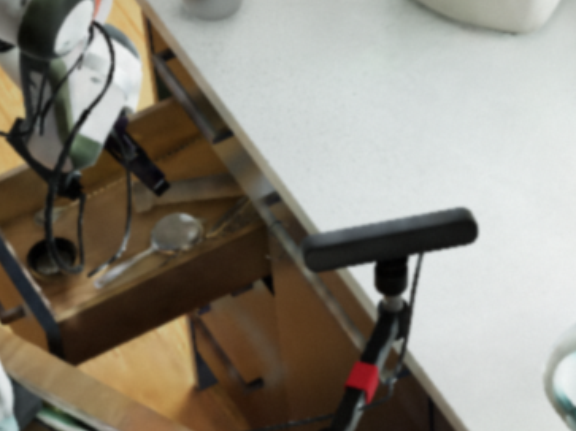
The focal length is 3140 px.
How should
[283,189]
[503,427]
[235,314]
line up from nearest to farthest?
[503,427] < [283,189] < [235,314]

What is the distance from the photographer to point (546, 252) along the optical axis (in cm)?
375.6

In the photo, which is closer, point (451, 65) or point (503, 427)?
point (503, 427)

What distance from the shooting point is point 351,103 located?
12.893 feet

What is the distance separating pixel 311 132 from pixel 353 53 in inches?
5.57

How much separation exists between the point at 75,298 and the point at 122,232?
0.415 feet

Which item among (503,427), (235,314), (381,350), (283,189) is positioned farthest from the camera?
(235,314)

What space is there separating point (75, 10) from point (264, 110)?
607 millimetres

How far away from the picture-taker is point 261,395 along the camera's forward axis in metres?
4.476

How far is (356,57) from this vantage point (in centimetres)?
397.9

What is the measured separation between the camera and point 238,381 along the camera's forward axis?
442.5 cm

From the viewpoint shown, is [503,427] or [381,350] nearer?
[381,350]

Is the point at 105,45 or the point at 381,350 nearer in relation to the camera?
the point at 381,350

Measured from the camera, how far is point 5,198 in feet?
13.803

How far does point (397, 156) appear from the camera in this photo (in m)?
3.869

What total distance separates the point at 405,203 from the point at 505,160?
0.455 ft

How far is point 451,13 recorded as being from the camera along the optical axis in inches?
157.35

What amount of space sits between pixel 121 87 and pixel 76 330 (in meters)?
0.423

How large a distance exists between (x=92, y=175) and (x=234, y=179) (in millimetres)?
199

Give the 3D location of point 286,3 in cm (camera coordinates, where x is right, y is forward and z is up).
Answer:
(-0.2, 404.8, 27.3)

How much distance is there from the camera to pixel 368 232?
305.9cm

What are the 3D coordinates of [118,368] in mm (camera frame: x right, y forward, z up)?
(-262, 4835, -236)

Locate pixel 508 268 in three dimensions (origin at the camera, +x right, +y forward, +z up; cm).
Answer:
(26.3, 374.4, -6.3)
